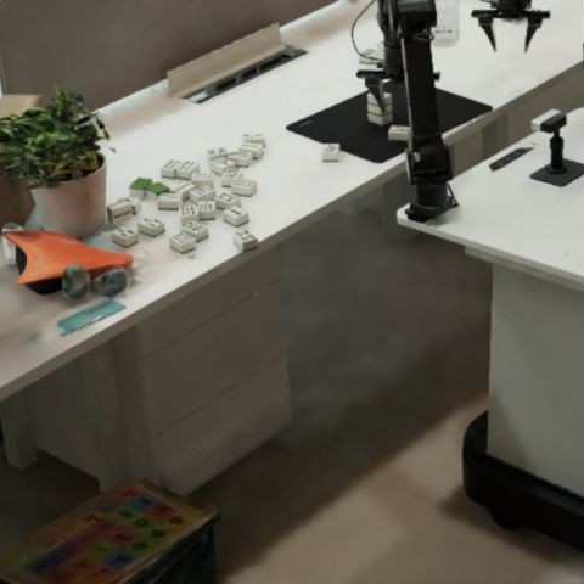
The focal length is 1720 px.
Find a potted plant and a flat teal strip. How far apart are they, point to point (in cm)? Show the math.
Potted plant: at (67, 174), depth: about 326.7 cm
Flat teal strip: at (82, 316), depth: about 303.2 cm
Gap in the image plane: about 27.6 cm
Depth gap = 326.7 - 303.2 = 23.5 cm
Distance = sqrt(gap in the image plane^2 + depth gap^2) = sqrt(27.6^2 + 23.5^2) = 36.2 cm
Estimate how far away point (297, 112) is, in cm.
377.7
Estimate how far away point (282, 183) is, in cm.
347.2
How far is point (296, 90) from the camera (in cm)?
388.4
